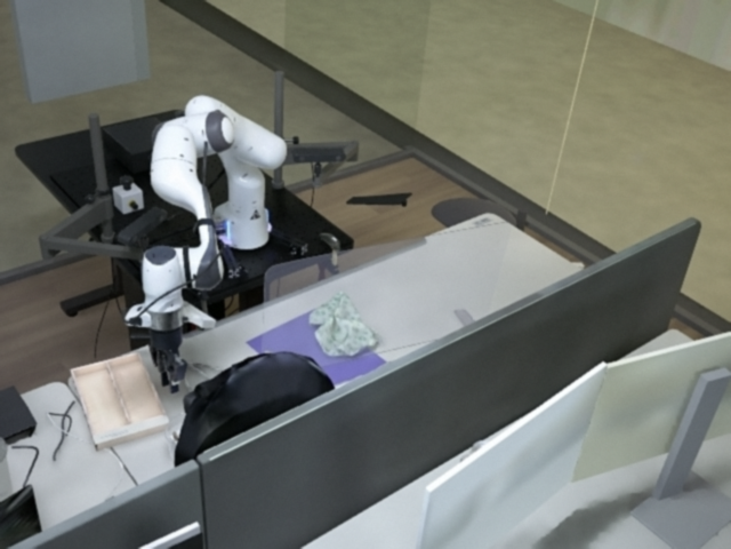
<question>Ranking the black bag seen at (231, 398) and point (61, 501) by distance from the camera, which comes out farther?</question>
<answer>Point (61, 501).</answer>
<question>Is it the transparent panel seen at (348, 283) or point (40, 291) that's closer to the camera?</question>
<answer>The transparent panel seen at (348, 283).</answer>
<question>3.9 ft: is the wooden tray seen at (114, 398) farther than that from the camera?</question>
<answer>Yes.</answer>
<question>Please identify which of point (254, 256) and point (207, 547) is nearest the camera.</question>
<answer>Point (207, 547).</answer>
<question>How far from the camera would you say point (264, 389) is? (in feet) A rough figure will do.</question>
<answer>5 ft.</answer>
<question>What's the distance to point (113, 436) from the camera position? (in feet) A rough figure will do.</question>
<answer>7 ft.</answer>
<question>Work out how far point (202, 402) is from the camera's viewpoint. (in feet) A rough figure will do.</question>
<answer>5 ft.</answer>
